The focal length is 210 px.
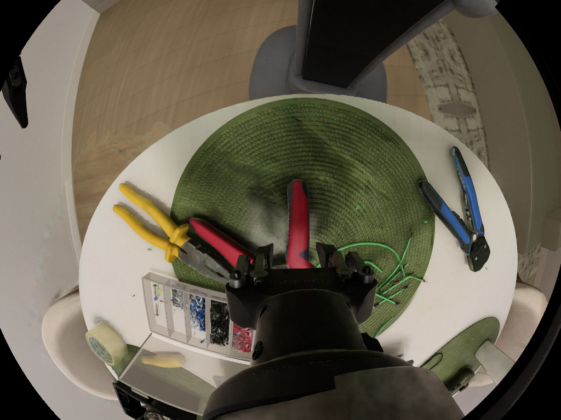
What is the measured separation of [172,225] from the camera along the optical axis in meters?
0.24

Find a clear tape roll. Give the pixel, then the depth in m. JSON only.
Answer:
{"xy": [115, 349], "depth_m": 0.267}

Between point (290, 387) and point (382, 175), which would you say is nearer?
point (290, 387)

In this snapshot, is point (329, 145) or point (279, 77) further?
point (279, 77)

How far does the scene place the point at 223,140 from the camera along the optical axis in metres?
0.24

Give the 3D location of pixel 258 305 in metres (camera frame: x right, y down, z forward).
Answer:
(-0.011, 0.049, 0.099)

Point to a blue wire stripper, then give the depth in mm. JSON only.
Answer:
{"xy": [476, 248], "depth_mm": 225}

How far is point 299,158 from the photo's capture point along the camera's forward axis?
0.24 m

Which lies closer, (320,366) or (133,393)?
(320,366)

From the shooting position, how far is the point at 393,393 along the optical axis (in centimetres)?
2.5

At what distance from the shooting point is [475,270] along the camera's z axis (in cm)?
22.7

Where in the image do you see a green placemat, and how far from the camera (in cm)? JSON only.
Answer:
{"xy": [457, 350], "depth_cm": 29.0}

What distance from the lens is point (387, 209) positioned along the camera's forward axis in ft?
0.81

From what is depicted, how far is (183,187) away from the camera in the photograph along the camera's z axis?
24.8cm

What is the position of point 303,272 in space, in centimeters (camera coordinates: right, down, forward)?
(1.5, 4.1, 13.4)

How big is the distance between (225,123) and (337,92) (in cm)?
51.5

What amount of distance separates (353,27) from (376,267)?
0.39 m

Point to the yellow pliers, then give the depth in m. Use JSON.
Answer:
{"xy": [204, 260], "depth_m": 0.236}

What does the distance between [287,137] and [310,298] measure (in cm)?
19.7

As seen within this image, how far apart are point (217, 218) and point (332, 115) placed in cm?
19.0

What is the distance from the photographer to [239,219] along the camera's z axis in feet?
0.83
